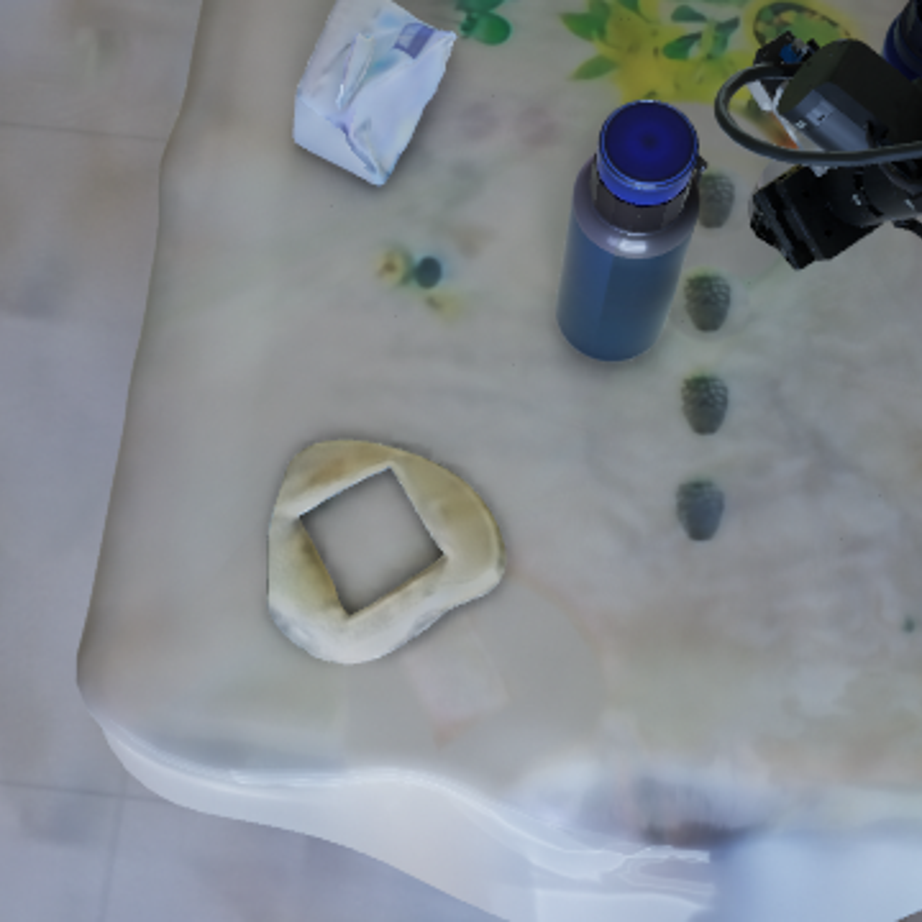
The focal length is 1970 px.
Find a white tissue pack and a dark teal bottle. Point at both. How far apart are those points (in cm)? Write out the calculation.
White tissue pack: pixel (400, 62), depth ≈ 149.1 cm
Dark teal bottle: pixel (605, 275), depth ≈ 133.9 cm
Offset in the image plane ≈ 22.5 cm
Depth offset = 149.1 − 133.9 = 15.2 cm
Total distance = √(offset in the image plane² + depth offset²) = √(22.5² + 15.2²) = 27.2 cm
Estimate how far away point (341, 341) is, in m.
1.487
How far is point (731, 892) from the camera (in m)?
1.404
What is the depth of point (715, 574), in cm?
143.0
